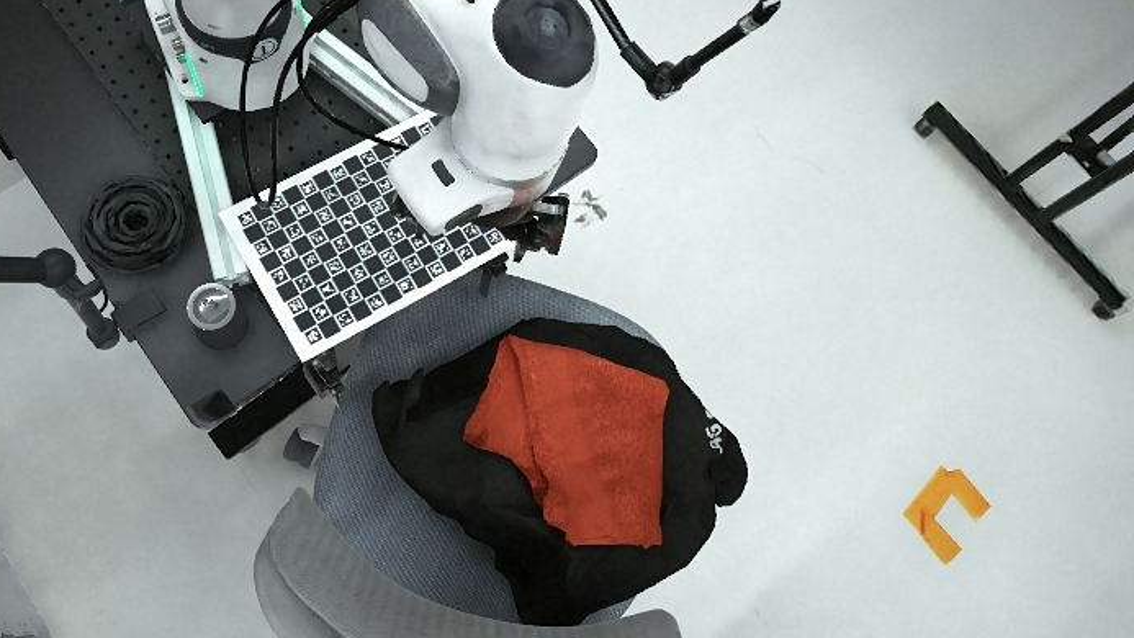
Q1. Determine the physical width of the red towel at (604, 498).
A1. roughly 0.256 m

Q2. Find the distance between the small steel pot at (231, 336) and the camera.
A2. roughly 1.194 m

